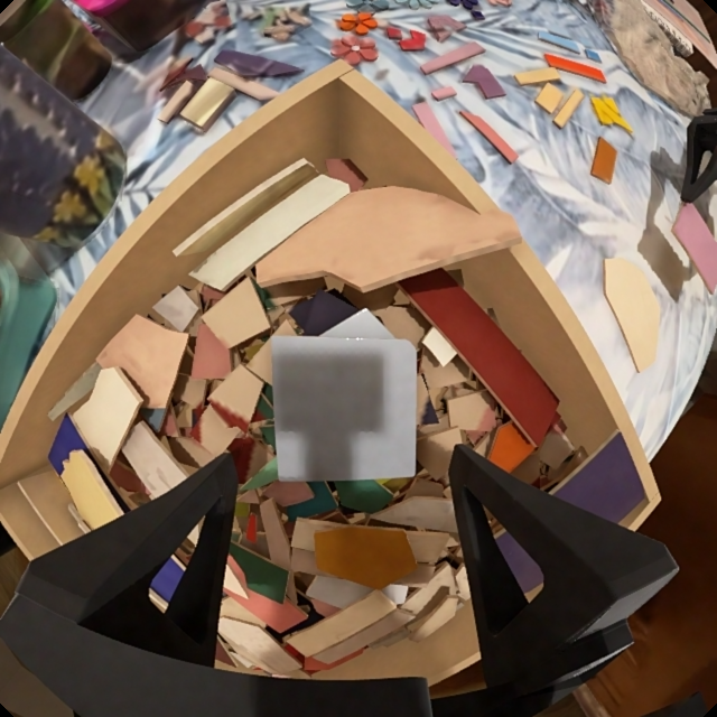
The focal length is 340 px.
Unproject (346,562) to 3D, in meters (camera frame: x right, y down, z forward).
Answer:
(-0.007, 0.115, 0.169)

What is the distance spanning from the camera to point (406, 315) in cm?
17.4

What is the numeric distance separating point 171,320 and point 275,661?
247mm

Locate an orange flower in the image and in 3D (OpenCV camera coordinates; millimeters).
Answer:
[347,25], at (-8, -263, 180)

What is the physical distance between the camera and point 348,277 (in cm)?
12.5

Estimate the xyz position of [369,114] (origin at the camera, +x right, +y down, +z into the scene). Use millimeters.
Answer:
(4, -102, 119)

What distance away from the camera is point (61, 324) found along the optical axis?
0.112 m

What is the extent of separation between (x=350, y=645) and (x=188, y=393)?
19.9 cm

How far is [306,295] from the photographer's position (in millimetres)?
170

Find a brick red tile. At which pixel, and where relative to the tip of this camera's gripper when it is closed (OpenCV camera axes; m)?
(538, 401), offset (0.103, -0.012, 0.057)

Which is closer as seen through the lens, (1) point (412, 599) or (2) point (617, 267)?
(1) point (412, 599)

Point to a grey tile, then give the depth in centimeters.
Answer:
(332,394), 14.9 centimeters

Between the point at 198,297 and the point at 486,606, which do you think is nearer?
the point at 486,606

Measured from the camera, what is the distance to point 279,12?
17.5cm

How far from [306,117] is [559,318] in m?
0.137

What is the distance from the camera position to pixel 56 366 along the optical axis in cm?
12.2

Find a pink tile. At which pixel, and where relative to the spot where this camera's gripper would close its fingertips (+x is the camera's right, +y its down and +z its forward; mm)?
[691, 232], offset (255, -130, 47)

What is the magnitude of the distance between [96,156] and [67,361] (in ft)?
0.444

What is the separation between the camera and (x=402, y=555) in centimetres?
17.1

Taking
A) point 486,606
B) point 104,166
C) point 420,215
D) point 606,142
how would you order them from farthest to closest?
1. point 606,142
2. point 104,166
3. point 420,215
4. point 486,606

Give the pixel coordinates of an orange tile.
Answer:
(360, 556)

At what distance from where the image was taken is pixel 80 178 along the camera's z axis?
141 millimetres
